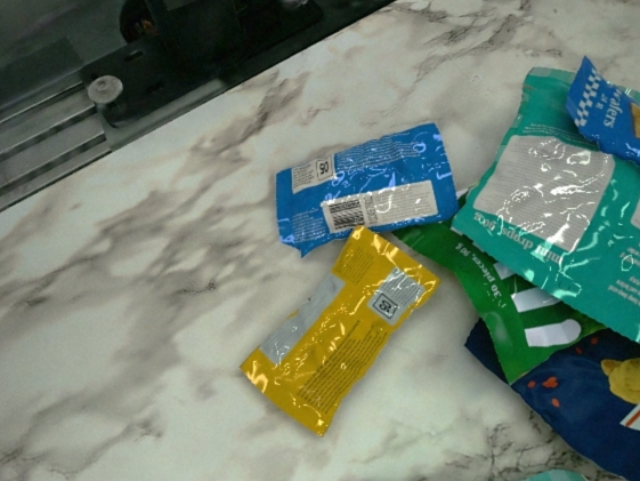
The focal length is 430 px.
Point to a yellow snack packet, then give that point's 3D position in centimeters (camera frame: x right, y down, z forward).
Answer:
(309, 337), at (-0.6, 5.6, 24.9)

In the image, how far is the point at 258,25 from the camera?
0.36 m

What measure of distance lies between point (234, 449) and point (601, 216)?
235mm

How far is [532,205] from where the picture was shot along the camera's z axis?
9.37 inches

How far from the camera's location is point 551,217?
0.23 meters

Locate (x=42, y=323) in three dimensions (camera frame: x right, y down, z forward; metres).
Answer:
(-0.180, 0.054, 0.276)

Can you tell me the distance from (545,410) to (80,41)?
1.467 ft

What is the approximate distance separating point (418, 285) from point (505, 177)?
79 millimetres

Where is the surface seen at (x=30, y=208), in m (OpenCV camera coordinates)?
(-0.211, -0.023, 0.311)

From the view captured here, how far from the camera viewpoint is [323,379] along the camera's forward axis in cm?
24.4

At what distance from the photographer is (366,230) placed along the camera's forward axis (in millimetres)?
273

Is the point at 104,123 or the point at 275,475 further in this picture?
the point at 104,123

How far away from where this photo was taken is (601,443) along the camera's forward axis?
8.43 inches

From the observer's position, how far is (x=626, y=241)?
0.22 m

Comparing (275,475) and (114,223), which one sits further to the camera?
(114,223)

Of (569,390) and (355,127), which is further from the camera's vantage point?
(355,127)

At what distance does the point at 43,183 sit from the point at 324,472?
284 mm

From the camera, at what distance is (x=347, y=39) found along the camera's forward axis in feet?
1.20
